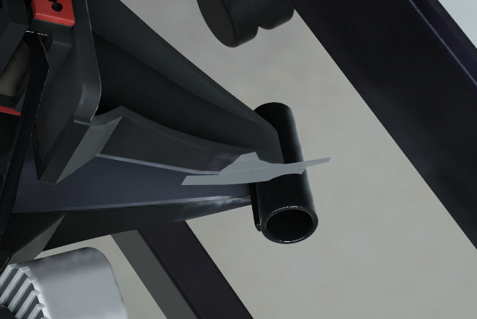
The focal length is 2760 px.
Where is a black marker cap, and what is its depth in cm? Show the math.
Location: (288, 219)
Edges: (276, 177), (291, 244)
Apparent size = sqrt((291 - 276)^2 + (244 - 177)^2) = 69 px
True size: about 1.7 cm
Depth = focal length * true size / apparent size = 2760 * 1.7 / 69 = 68.0 cm
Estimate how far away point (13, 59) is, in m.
0.629
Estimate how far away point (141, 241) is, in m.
1.206
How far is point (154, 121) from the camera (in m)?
0.666
